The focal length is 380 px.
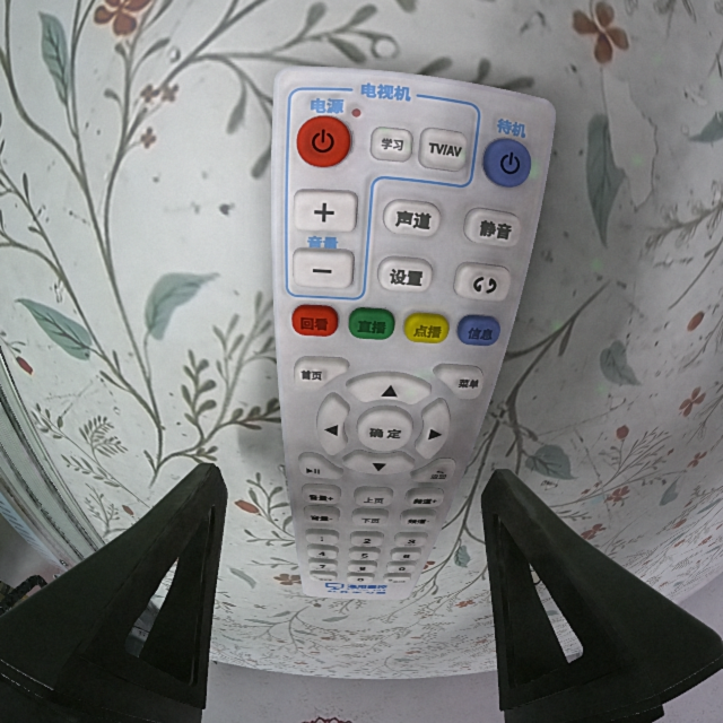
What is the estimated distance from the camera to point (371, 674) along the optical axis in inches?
17.02

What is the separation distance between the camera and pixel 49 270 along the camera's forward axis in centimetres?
8.0

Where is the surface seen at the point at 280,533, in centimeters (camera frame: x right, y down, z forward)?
(-3.6, 7.6, 15.1)

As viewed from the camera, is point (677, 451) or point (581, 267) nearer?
point (581, 267)

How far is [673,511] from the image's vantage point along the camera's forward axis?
160mm

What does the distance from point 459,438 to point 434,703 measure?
725mm

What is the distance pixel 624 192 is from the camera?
0.225 feet

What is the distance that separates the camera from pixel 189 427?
113 mm

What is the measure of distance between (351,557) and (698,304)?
0.469ft

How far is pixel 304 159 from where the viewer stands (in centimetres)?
5.3

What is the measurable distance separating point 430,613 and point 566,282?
246mm

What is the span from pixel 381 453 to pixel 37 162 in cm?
11.9

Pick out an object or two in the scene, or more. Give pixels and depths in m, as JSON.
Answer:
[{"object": "white remote control", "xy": [389, 227], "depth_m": 0.059}]

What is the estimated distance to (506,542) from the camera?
91mm

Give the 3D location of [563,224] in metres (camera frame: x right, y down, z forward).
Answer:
(0.047, -0.032, 0.075)

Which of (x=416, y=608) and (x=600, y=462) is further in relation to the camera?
(x=416, y=608)

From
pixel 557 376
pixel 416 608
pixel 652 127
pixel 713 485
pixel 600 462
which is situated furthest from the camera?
pixel 416 608

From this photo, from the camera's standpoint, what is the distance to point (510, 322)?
0.071 meters
